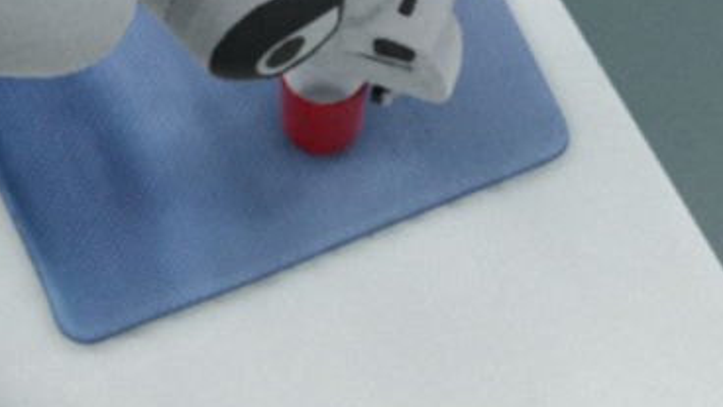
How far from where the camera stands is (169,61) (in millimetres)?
2060

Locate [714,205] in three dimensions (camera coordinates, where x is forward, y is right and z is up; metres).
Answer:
(2.848, 0.390, -0.002)

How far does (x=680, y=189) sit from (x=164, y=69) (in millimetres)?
952

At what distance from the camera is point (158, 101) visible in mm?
2045

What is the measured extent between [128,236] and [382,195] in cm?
19.9

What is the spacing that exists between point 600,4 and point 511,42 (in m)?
0.888

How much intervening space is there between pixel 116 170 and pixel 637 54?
104.9 centimetres

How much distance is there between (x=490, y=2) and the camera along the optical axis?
2097 millimetres

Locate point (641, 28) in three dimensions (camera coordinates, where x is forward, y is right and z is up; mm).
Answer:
(2941, 320, 200)

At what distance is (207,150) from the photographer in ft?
6.654

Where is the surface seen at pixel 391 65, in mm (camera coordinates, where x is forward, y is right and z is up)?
(1889, 22, 101)

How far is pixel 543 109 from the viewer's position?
205.7 cm

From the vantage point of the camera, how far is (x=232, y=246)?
78.50 inches

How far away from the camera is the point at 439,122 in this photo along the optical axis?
2047mm

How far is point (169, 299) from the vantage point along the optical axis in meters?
1.973

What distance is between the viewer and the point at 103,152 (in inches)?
79.66
